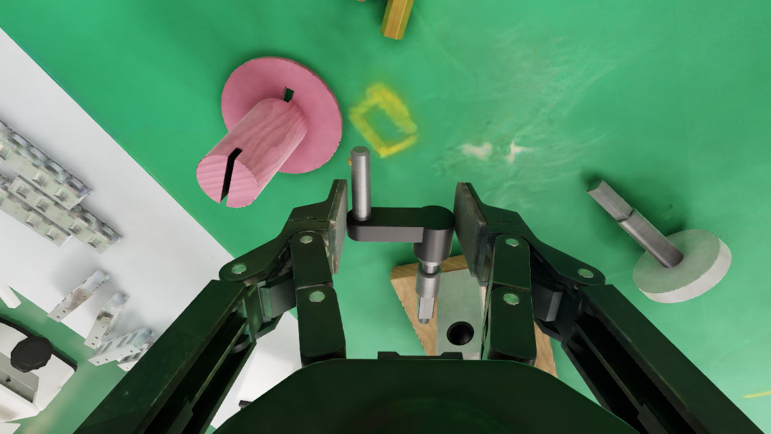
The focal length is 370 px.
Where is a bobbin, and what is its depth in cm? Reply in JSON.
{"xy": [303, 123], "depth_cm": 20.6}
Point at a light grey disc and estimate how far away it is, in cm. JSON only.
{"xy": [691, 269], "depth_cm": 19.6}
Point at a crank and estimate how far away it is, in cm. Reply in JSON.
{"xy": [386, 222], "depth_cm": 15.9}
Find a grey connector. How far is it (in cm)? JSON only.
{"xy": [96, 240], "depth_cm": 44.6}
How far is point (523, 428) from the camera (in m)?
0.06
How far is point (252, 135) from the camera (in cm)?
16.8
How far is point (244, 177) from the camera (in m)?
0.16
